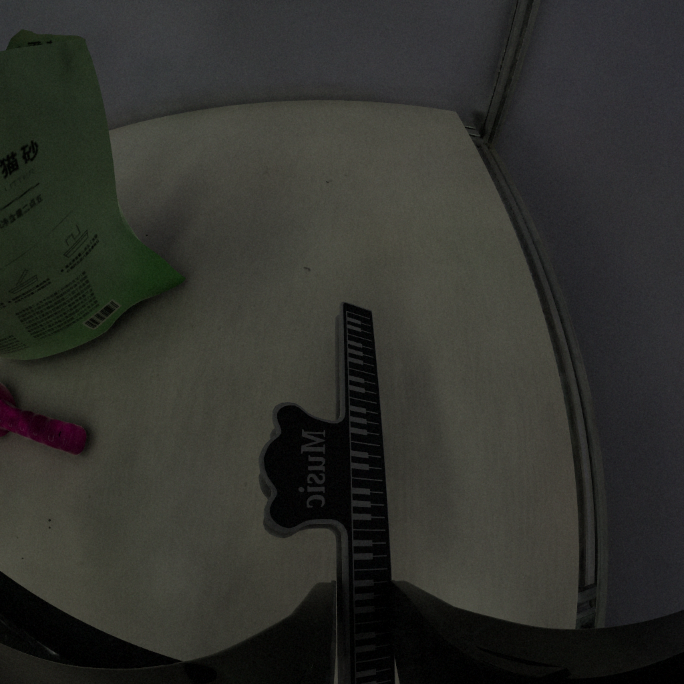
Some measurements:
To line the gripper up with the clip in its own frame, it must move 22 mm up.
Getting the TCP in line with the surface at (169, 345) takes 144 mm to the left and 28 mm up.
Getting the TCP in line with the surface at (449, 316) takes 78 mm to the right and 46 mm up.
